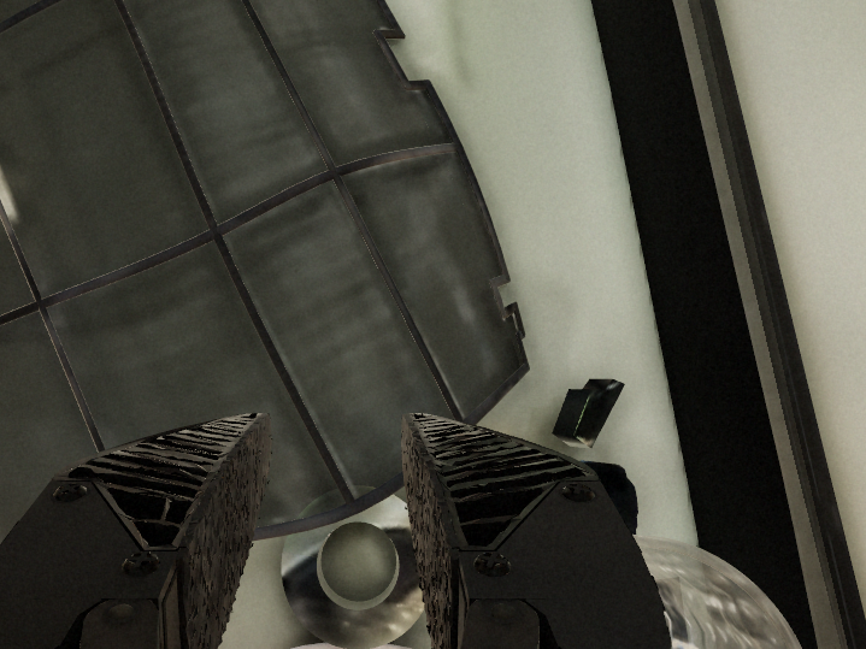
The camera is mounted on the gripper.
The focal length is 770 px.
In the wrist view, the vertical jog that puts the tool tip in line with the long black plastic strip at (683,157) is 54 millimetres up.
I need to move sideways to line up with the long black plastic strip, and the move is 127 millimetres to the right.
The left-right offset of the point at (767,422) with respect to the end effector is 137 millimetres to the right.
Distance from the claw tips to the point at (778,361) is estimated at 193 millimetres.
The long black plastic strip lies ahead of the gripper tips, along the gripper axis, by 132 millimetres.
